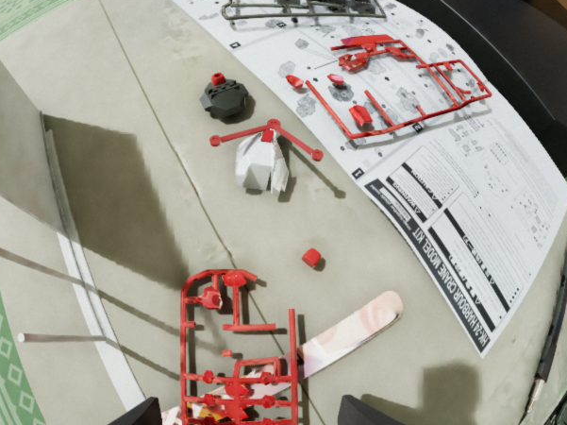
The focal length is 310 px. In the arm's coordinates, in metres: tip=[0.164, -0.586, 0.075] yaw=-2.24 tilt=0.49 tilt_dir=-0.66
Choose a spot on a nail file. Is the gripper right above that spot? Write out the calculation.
Nail file: pixel (321, 348)
Where the gripper would land: (249, 403)
Offset right in the picture: about 0.031 m
Offset up in the picture: about 0.022 m
Picture right, in the arm's axes = (cos(yaw), sin(yaw)) = (cos(-2.24), sin(-2.24)) = (-0.620, -0.784)
Picture up, in the arm's axes = (-sin(yaw), cos(yaw)) = (0.784, -0.620)
Move = offset right * picture right + offset up * picture up = 0.031 * (-0.620, -0.784) + 0.022 * (0.784, -0.620) = (-0.002, -0.038) m
Goal = tip + move = (0.164, -0.586) + (-0.002, -0.038) = (0.162, -0.624) m
Length of the move = sqrt((-0.002)^2 + (-0.038)^2) = 0.038 m
Lined up (within 0.02 m)? 0.038 >= 0.02, so no
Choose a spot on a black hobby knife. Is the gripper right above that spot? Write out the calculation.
Black hobby knife: pixel (542, 374)
Where the gripper would land: (249, 403)
Offset right in the picture: about 0.178 m
Offset up in the picture: about -0.017 m (measured in the arm's xy plane; from this camera angle, the point appears above the landing spot)
Picture right, in the arm's axes = (cos(yaw), sin(yaw)) = (cos(-2.24), sin(-2.24)) = (-0.620, -0.784)
Picture up, in the arm's axes = (-sin(yaw), cos(yaw)) = (0.784, -0.620)
Move = offset right * picture right + offset up * picture up = 0.178 * (-0.620, -0.784) + (-0.017) * (0.784, -0.620) = (-0.124, -0.129) m
Goal = tip + move = (0.164, -0.586) + (-0.124, -0.129) = (0.040, -0.715) m
Length of the move = sqrt((-0.124)^2 + (-0.129)^2) = 0.179 m
Lined up (within 0.02 m)? 0.179 >= 0.02, so no
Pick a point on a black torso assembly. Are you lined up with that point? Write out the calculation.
Black torso assembly: pixel (228, 93)
Where the gripper would land: (249, 403)
Offset right in the picture: about -0.011 m
Offset up in the picture: about 0.153 m
Picture right, in the arm's axes = (cos(yaw), sin(yaw)) = (cos(-2.24), sin(-2.24)) = (-0.620, -0.784)
Picture up, in the arm's axes = (-sin(yaw), cos(yaw)) = (0.784, -0.620)
Move = offset right * picture right + offset up * picture up = -0.011 * (-0.620, -0.784) + 0.153 * (0.784, -0.620) = (0.127, -0.086) m
Goal = tip + move = (0.164, -0.586) + (0.127, -0.086) = (0.291, -0.672) m
Length of the move = sqrt(0.127^2 + (-0.086)^2) = 0.153 m
Lined up (within 0.02 m)? 0.153 >= 0.02, so no
